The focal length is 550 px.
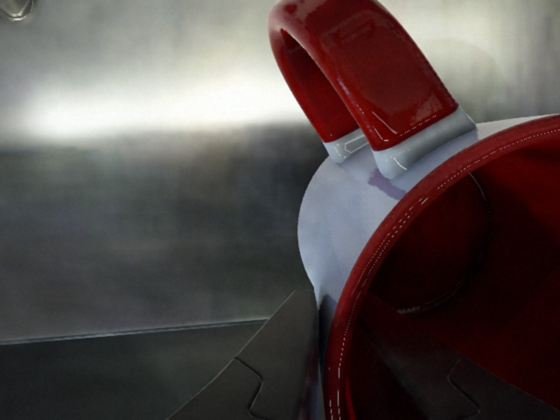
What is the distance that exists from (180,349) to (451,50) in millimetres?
191

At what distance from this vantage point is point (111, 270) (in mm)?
278

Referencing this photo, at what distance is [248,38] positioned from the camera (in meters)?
0.260

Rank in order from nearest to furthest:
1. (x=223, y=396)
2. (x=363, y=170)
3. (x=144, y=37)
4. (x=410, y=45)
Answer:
(x=223, y=396) → (x=410, y=45) → (x=363, y=170) → (x=144, y=37)

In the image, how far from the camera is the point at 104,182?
0.270 metres

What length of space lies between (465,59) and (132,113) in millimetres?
160

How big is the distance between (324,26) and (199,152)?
0.568 feet

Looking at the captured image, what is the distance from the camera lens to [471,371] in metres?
0.072

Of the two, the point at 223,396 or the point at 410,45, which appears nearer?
the point at 223,396

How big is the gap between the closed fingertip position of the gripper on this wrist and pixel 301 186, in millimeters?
165

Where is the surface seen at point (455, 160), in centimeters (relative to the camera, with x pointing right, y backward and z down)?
(2.7, -8.4, -0.8)

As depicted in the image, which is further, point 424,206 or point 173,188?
point 173,188

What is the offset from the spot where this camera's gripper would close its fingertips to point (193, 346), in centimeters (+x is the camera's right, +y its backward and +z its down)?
(-5.0, -15.3, 4.4)

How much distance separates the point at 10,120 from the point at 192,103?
0.284 ft

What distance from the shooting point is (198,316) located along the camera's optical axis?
11.18 inches

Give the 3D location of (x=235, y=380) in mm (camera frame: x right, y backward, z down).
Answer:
(-6, -70, 22)

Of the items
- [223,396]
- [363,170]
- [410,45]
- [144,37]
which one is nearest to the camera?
[223,396]

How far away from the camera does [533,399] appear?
64 mm

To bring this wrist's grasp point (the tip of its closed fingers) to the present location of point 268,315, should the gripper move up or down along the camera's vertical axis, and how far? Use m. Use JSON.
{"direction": "down", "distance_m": 0.033}

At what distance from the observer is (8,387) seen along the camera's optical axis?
240 mm

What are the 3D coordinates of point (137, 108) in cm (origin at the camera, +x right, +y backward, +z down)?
(-6.8, -26.4, -4.9)

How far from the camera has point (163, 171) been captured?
27.0 centimetres

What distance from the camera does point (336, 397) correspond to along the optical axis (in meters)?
0.088

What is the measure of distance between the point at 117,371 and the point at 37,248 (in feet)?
0.252

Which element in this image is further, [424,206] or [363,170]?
[363,170]

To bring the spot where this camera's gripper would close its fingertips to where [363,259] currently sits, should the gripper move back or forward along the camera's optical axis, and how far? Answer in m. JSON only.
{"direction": "back", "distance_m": 0.027}

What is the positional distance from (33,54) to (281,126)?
4.73 inches
